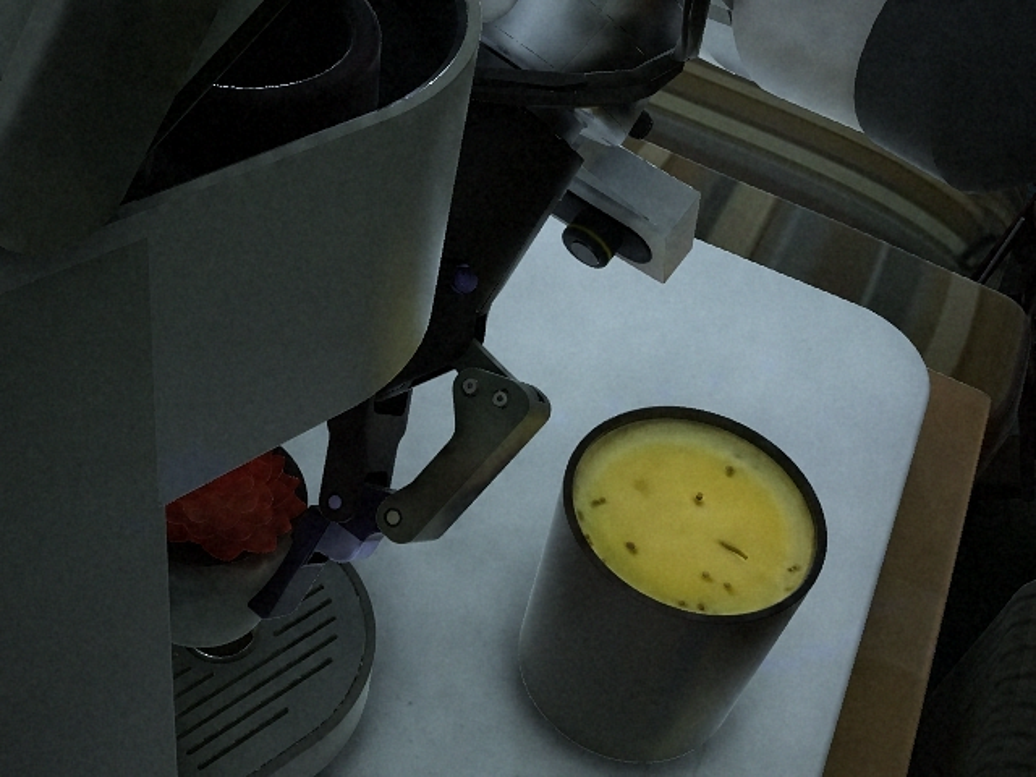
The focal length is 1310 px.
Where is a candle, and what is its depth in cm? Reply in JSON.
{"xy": [624, 611], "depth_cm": 40.6}
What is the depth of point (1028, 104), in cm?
36.3
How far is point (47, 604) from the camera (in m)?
0.272
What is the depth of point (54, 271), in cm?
21.3
